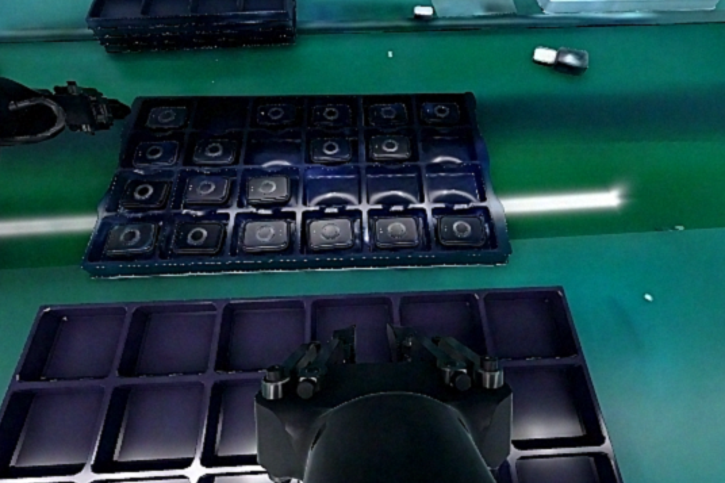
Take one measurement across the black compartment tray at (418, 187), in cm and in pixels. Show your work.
Real size ≈ 45.1 cm
Opposite edges: (108, 188), (489, 175)
Apparent size = √((489 − 108)² + (188 − 175)²) = 381 px
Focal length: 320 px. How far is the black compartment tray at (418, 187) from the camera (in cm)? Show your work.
Depth = focal length × real size ÷ apparent size = 320 × 45.1 ÷ 381 = 37.9 cm
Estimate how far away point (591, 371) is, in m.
0.31
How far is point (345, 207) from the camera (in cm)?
35.5
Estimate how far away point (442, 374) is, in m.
0.12
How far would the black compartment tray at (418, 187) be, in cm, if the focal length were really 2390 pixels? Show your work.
Depth = focal length × real size ÷ apparent size = 2390 × 45.1 ÷ 381 = 282.9 cm
